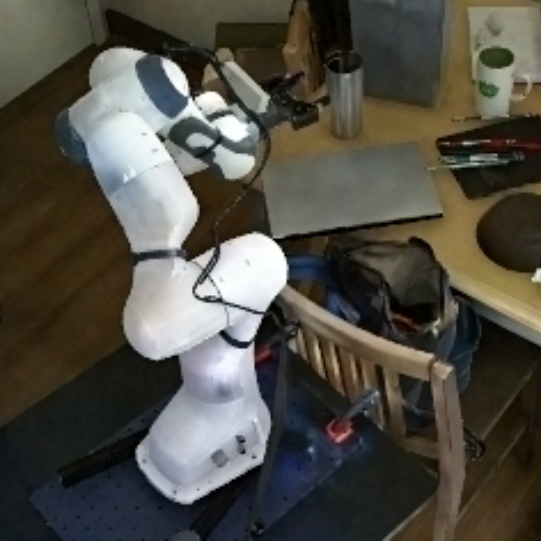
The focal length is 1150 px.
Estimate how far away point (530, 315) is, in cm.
214.5
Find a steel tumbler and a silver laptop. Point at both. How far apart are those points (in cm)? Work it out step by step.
Steel tumbler: pixel (349, 90), depth ≈ 240.2 cm
Silver laptop: pixel (365, 202), depth ≈ 232.0 cm
Difference across the image ≈ 23.3 cm
Depth difference = 240.2 - 232.0 = 8.2 cm
Distance = √(difference across the image² + depth difference²) = √(23.3² + 8.2²) = 24.7 cm
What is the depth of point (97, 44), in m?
3.998
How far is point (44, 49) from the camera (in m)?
3.788
